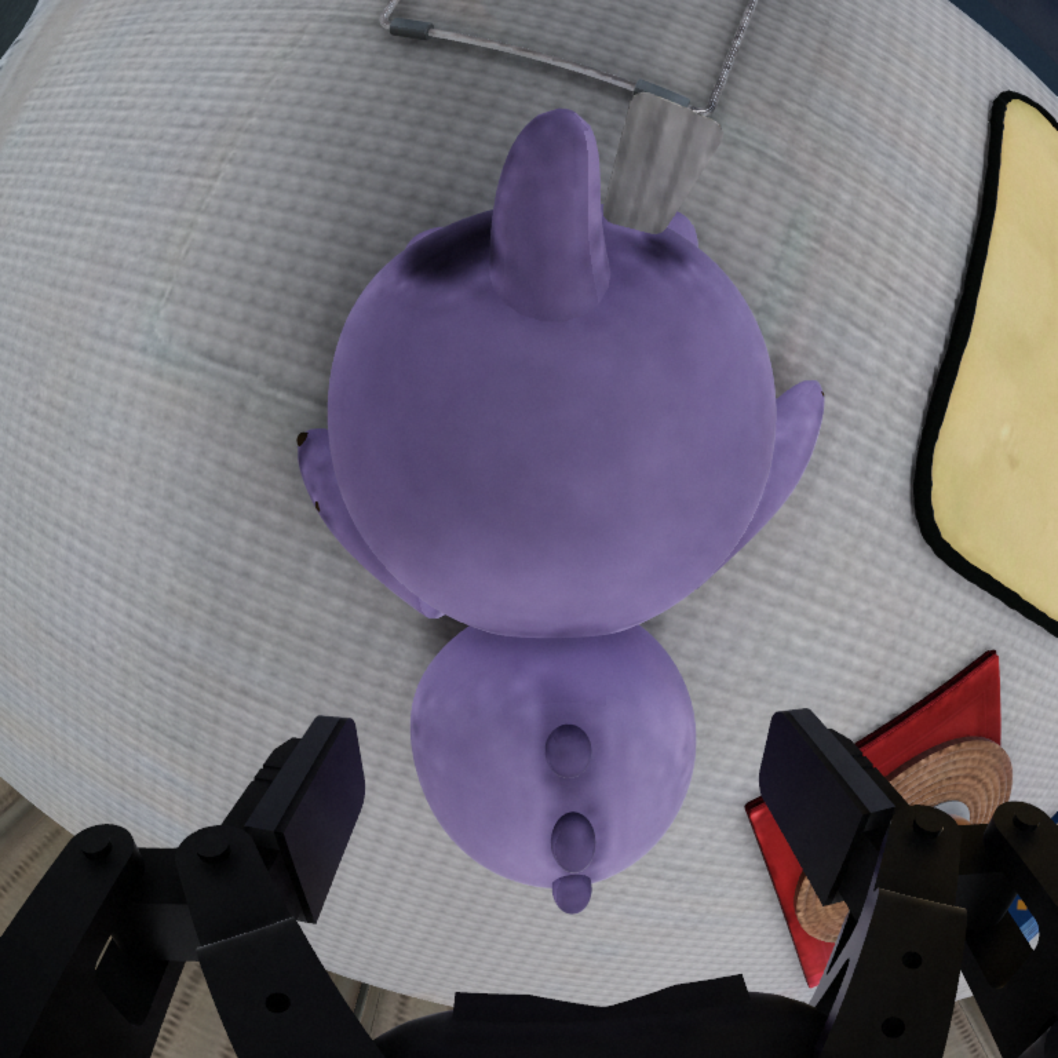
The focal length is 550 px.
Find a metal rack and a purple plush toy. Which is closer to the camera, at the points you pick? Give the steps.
Metal rack: pixel (397, 26), depth: about 15.1 cm
Purple plush toy: pixel (518, 362), depth: about 10.2 cm
Compare the depths: 10.2 < 15.1
Closer: purple plush toy
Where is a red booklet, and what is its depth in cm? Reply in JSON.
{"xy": [893, 740], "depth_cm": 20.7}
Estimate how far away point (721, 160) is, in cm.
16.9
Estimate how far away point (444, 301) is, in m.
0.106
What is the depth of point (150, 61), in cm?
15.3
